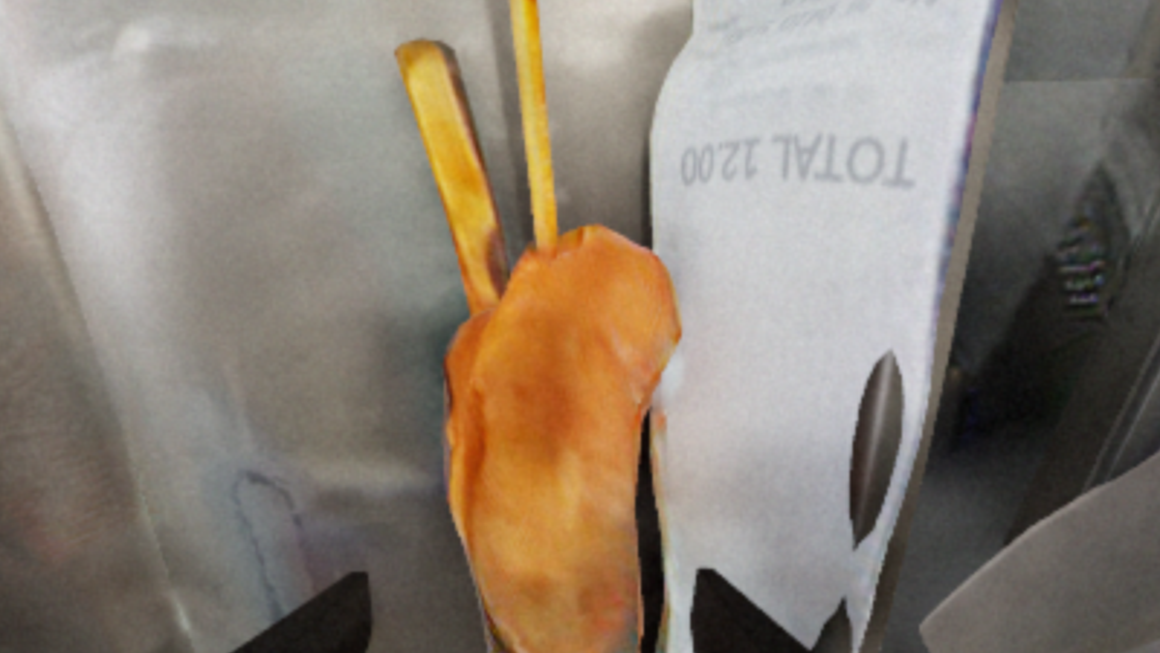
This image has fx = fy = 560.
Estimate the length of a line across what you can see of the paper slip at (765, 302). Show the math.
True size ≈ 5.0 cm
Edge pixels: (673, 282), (936, 339)
Size in pixels = √((936 - 673)² + (339 - 282)²) = 269 px
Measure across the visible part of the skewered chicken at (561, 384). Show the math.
True size ≈ 5.1 cm
Edge pixels: (443, 398), (660, 373)
Size in pixels = √((660 - 443)² + (398 - 373)²) = 218 px
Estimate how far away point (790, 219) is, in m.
0.093
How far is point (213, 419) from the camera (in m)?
0.143
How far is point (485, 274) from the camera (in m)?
0.125
